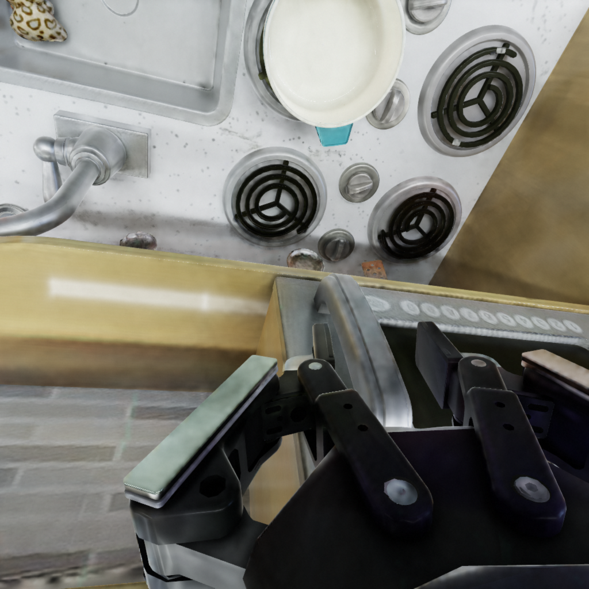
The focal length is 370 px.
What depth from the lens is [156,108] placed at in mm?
395

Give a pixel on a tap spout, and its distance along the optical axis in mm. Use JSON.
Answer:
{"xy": [43, 214], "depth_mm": 276}

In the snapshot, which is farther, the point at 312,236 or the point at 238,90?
the point at 312,236

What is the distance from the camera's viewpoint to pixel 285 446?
18.8cm

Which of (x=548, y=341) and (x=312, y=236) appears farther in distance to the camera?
(x=312, y=236)

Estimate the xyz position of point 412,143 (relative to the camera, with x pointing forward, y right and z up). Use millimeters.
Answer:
(458, 146, 187)

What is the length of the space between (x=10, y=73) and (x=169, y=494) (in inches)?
17.95

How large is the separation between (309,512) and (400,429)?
1.41 inches

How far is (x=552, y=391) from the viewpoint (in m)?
0.110

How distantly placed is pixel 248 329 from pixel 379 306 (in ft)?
0.326

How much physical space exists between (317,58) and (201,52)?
0.149m

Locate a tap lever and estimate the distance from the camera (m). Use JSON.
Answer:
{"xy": [50, 183], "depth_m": 0.378}

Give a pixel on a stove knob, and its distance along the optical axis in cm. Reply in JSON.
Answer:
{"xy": [353, 185], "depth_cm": 46.9}

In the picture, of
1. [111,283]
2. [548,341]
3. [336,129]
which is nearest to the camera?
[111,283]

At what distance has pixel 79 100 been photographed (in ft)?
1.259

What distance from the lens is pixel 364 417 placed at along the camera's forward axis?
0.302ft

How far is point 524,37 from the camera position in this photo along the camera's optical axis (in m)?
0.401

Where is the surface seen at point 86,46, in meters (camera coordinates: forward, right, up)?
(0.410, -0.230, 0.274)

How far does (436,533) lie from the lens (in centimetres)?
6.9

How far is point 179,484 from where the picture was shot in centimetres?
7.9
